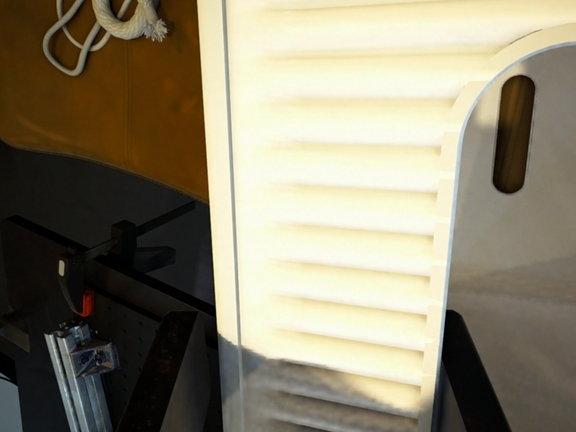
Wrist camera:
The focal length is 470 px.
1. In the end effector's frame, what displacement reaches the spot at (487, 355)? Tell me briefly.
12.6 cm right, 17.0 cm down and 17.5 cm forward from the fingertips.
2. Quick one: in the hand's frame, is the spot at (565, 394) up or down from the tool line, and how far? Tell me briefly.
That's 16.0 cm down, gripper frame.
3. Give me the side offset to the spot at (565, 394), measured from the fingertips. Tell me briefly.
Roughly 15.7 cm right for the spot at (565, 394).
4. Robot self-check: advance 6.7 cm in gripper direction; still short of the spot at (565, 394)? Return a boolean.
true
